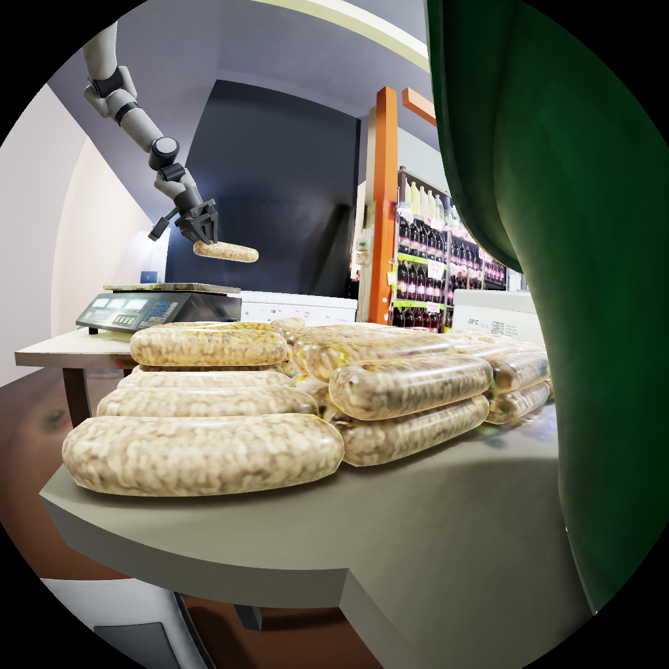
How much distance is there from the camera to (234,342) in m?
0.233

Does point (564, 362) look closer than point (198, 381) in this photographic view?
Yes

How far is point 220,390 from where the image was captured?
16.9cm

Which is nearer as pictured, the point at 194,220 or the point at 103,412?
the point at 103,412

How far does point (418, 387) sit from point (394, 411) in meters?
0.022

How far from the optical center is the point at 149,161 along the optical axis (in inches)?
14.89

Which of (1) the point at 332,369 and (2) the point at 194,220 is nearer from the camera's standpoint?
(1) the point at 332,369

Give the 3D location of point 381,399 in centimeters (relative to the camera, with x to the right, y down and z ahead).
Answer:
(2.5, 3.5, 13.9)

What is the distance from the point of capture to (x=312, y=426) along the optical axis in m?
0.135

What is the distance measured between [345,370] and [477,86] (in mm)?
147

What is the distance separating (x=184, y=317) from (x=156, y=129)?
427 mm

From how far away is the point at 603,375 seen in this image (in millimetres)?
42

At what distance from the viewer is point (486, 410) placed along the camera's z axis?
0.195 metres

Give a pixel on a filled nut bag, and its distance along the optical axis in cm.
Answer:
(243, 257), 56.0 cm

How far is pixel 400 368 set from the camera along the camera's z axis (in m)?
0.158

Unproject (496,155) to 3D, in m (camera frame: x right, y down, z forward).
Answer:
(0.057, -0.063, 0.065)

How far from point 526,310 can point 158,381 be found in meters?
0.729

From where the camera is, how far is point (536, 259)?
7.3 centimetres
